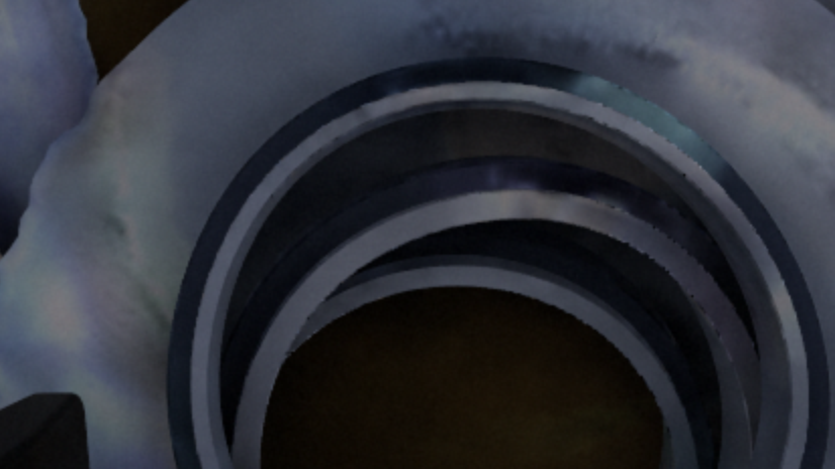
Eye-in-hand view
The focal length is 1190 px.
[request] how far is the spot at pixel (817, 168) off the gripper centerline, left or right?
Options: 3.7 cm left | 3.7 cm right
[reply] 3.7 cm right
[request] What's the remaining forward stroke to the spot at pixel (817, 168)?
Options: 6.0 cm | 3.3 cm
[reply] 3.3 cm
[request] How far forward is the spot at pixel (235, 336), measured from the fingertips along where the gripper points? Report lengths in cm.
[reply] 2.8 cm
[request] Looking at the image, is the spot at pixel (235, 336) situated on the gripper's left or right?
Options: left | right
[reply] left
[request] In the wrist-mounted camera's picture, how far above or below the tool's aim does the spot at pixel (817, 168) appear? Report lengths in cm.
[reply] 1.7 cm up
